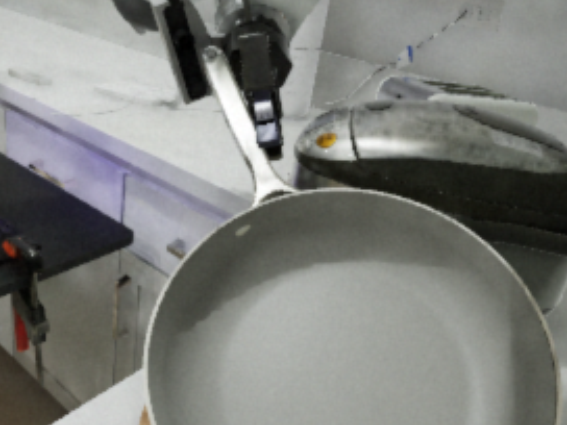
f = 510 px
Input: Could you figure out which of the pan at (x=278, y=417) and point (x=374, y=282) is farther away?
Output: Comparing the pan at (x=278, y=417) with point (x=374, y=282), the object at greater depth is point (x=374, y=282).
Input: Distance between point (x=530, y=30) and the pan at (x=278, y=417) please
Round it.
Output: The distance separating point (x=530, y=30) and the pan at (x=278, y=417) is roughly 104cm.
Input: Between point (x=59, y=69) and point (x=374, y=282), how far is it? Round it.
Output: Measured point to point, point (x=374, y=282) and point (x=59, y=69) are 122cm apart.
